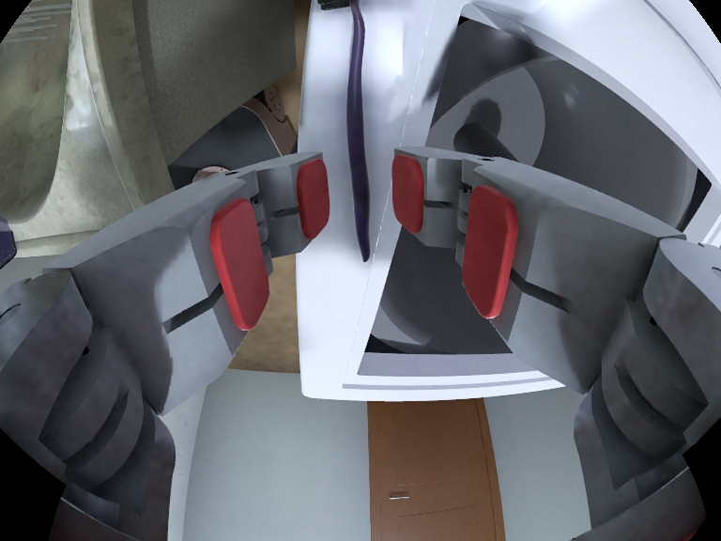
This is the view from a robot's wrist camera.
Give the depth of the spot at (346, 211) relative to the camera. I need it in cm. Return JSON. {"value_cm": 18.7}
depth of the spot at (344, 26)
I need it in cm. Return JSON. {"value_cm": 10.7}
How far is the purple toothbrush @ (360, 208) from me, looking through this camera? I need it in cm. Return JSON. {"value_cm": 16.5}
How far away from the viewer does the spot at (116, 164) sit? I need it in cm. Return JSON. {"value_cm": 17.1}
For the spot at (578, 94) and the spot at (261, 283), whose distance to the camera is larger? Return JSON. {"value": "spot at (578, 94)"}
